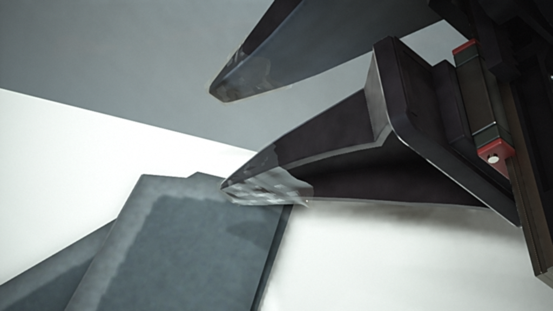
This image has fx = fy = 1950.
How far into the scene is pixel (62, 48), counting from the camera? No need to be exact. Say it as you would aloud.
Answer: One hundred ten centimetres.
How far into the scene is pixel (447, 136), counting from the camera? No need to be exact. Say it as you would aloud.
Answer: Forty-six centimetres.
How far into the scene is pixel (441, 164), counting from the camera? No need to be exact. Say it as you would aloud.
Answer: Forty-six centimetres.
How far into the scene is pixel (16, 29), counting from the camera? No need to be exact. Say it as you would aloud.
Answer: One hundred ten centimetres.
